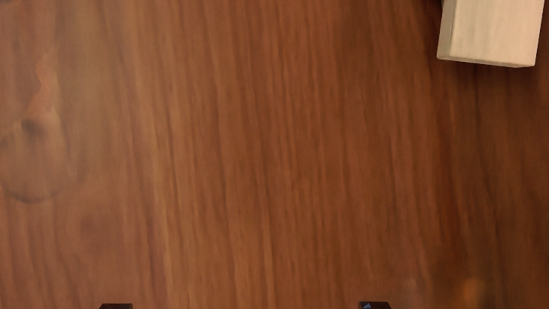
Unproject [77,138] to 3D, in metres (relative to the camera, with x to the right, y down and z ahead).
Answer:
(-0.078, -0.006, 0.237)

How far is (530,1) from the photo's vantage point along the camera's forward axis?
196 millimetres

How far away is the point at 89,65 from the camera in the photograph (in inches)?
9.20

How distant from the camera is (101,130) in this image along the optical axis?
23.7 cm

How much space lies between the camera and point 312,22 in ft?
0.769

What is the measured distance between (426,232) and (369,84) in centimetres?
6.4

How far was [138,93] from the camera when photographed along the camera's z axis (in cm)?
23.5

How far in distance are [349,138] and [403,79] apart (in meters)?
0.032

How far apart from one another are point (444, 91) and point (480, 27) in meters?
0.046

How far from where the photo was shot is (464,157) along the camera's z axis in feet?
0.795

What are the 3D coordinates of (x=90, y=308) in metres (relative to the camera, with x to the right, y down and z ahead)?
(-0.075, 0.062, 0.245)

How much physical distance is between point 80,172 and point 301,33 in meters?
0.103

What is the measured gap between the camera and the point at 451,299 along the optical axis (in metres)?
0.249

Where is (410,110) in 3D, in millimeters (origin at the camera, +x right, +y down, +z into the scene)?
(54, -18, 239)

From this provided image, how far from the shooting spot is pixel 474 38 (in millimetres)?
197

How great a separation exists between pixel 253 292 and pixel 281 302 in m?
0.012

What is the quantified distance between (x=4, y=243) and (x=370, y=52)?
0.164 m

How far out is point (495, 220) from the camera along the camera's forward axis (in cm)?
24.5
